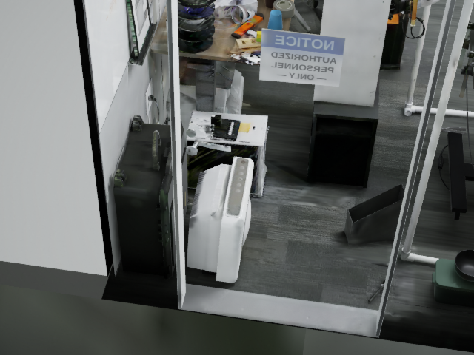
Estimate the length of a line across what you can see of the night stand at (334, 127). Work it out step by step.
Physical size ≈ 31.3 cm
Opposite edges: (311, 125), (376, 131)
Size in pixels = sqrt((376 - 311)^2 + (131 - 125)^2) = 65 px
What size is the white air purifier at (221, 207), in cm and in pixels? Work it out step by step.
Physical size ≈ 52.7 cm
Opposite edges: (212, 274), (227, 164)
Size in pixels = sqrt((227 - 212)^2 + (274 - 164)^2) = 111 px
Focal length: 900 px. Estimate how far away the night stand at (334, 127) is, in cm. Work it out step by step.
Depth = focal length * physical size / size in pixels = 900 * 31.3 / 65 = 433.4 cm
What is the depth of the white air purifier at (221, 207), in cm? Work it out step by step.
Depth = focal length * physical size / size in pixels = 900 * 52.7 / 111 = 427.3 cm
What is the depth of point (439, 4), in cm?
589.7
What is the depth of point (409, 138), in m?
4.971
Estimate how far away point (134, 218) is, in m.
3.974
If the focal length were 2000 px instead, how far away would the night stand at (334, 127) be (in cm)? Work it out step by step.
Depth = focal length * physical size / size in pixels = 2000 * 31.3 / 65 = 963.1 cm
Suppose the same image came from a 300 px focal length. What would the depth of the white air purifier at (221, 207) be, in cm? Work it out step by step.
Depth = focal length * physical size / size in pixels = 300 * 52.7 / 111 = 142.4 cm
